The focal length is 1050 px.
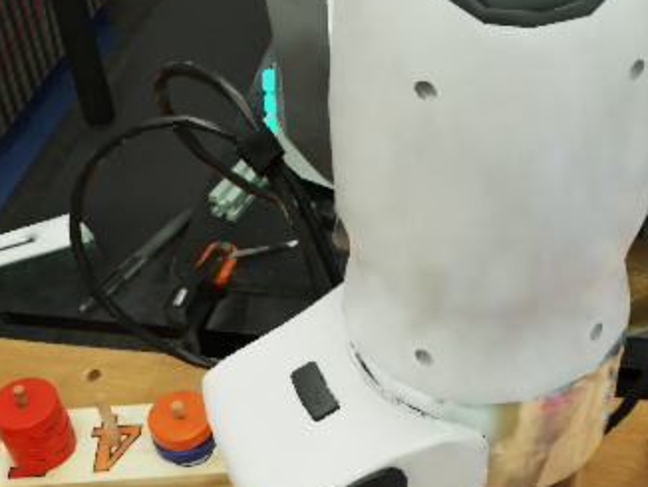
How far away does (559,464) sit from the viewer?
0.311 m

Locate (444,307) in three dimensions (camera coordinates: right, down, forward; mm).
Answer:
(31, 16, 268)

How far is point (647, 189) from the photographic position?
262 mm

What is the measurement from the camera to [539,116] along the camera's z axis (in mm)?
224

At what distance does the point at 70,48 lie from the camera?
1032 mm

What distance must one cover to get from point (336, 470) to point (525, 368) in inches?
2.40

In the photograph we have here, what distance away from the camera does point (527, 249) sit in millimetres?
247

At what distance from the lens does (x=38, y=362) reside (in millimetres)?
694

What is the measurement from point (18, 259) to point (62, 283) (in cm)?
4.0

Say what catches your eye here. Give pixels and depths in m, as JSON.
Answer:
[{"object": "wooden peg board", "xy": [118, 460], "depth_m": 0.616}]

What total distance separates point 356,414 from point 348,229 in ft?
0.197

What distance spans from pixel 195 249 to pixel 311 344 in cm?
61.3

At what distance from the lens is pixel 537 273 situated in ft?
0.827

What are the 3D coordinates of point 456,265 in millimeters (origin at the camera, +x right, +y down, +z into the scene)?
(32, 5, 253)

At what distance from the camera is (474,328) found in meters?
0.270
